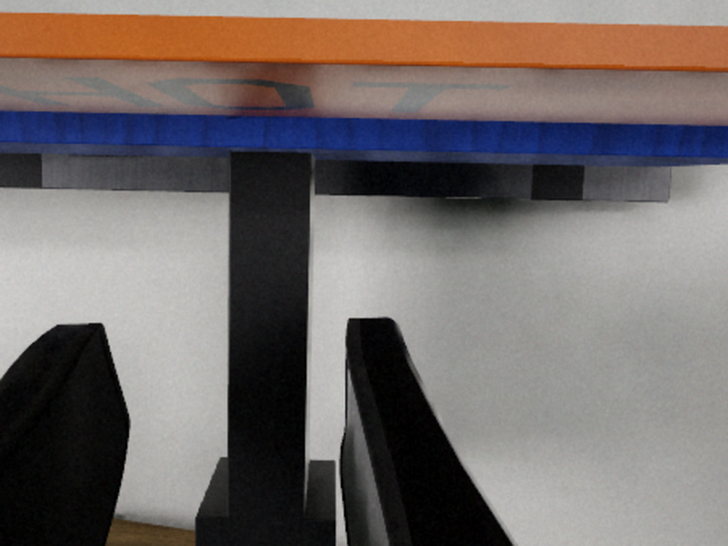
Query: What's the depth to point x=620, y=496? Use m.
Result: Point x=620, y=496 lies at roughly 0.161 m from the camera.
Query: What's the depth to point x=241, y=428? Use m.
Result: Point x=241, y=428 lies at roughly 0.107 m from the camera.
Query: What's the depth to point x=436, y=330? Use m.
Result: Point x=436, y=330 lies at roughly 0.154 m from the camera.
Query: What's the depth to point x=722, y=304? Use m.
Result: Point x=722, y=304 lies at roughly 0.156 m from the camera.
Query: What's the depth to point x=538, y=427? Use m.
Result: Point x=538, y=427 lies at roughly 0.158 m from the camera.
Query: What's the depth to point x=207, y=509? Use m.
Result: Point x=207, y=509 lies at roughly 0.111 m from the camera.
